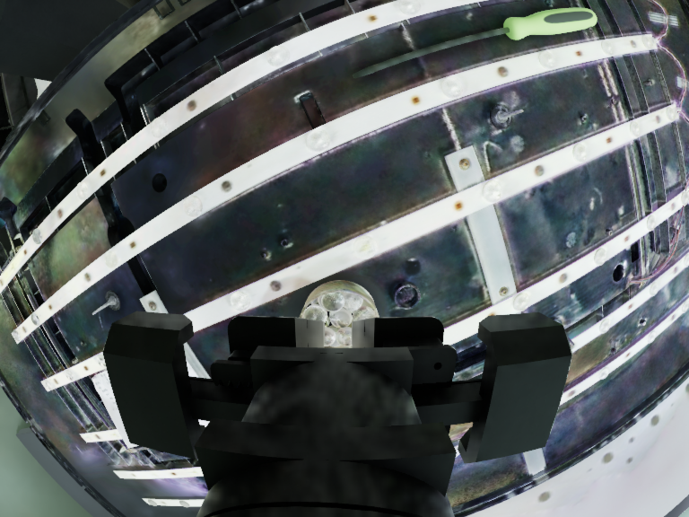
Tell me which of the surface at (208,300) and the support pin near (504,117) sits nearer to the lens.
the support pin near (504,117)

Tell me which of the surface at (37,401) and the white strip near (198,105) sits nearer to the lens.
the white strip near (198,105)

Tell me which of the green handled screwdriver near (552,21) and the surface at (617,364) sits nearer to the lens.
the green handled screwdriver near (552,21)

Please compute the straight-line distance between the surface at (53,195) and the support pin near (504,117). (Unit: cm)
about 39.6 centimeters

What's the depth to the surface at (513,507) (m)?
about 0.264 meters

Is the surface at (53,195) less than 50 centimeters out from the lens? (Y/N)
Y

